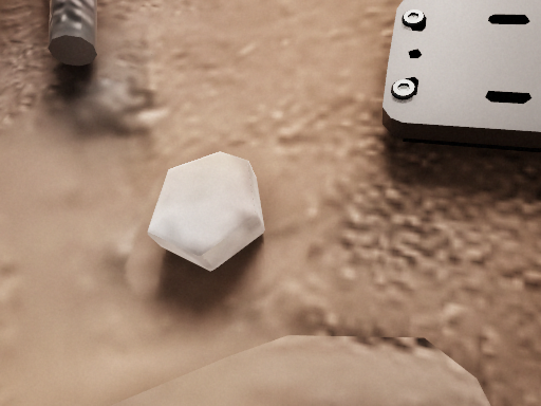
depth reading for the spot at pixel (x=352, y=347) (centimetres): 13
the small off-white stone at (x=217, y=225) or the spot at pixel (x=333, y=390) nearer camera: spot at pixel (x=333, y=390)
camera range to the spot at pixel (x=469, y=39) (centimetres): 18
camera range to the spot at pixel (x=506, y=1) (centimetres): 19
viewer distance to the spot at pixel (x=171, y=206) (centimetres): 17
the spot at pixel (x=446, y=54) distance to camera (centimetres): 18
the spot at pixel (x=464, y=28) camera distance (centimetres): 19
